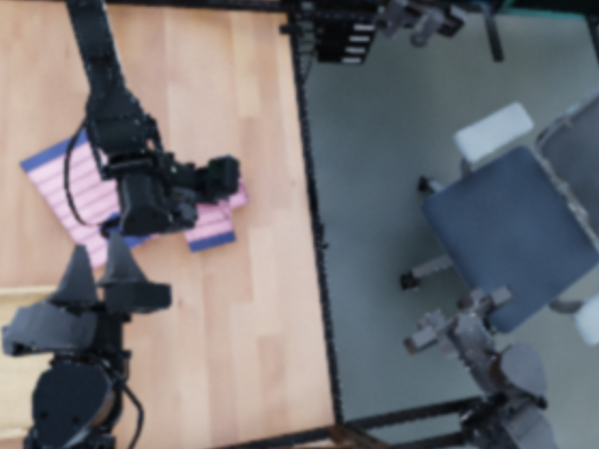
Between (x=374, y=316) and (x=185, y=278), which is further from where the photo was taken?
(x=374, y=316)

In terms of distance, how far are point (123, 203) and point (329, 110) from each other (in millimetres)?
1509

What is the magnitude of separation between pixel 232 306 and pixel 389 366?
1.086m

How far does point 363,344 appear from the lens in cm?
182.5

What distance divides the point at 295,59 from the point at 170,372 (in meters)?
0.667

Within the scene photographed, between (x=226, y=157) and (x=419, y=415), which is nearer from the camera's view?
(x=226, y=157)

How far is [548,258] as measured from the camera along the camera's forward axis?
4.903 feet

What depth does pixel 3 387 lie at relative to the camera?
83.5 cm

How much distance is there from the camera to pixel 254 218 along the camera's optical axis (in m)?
0.955

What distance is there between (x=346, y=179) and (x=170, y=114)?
1098mm

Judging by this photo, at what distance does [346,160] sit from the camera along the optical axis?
2021 millimetres

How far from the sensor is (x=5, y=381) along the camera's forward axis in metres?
0.838

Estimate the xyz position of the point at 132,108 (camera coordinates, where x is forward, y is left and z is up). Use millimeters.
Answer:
(654, 204, 146)

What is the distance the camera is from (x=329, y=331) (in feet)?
2.994

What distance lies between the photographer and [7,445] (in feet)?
2.688

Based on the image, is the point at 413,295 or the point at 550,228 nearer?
the point at 550,228

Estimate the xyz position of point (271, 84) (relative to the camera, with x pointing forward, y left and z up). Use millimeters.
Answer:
(1036, 52, 291)

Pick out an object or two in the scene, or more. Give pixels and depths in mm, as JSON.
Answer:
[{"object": "chair", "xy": [501, 228], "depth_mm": 1504}]
